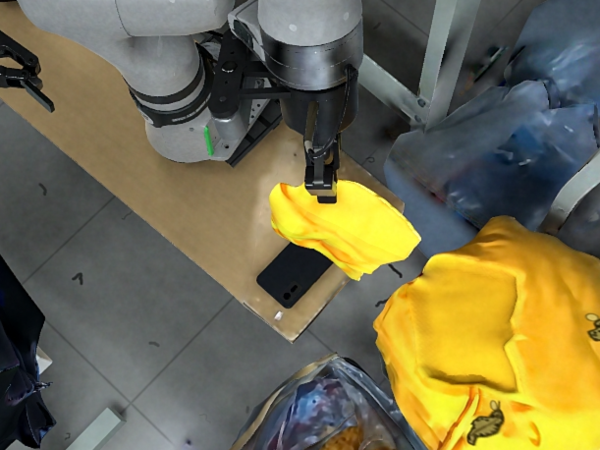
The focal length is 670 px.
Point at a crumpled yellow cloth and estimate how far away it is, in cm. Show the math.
Position in the image: (369, 227)
Edge pixels: (277, 184), (403, 259)
Apparent size = sqrt((403 - 277)^2 + (259 - 184)^2) = 147 px
Actual size ≈ 17.5 cm
Distance from the camera = focal length * actual size / apparent size = 670 * 17.5 / 147 = 79.8 cm
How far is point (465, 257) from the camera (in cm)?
107.1
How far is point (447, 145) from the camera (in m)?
1.479
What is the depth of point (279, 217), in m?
0.815
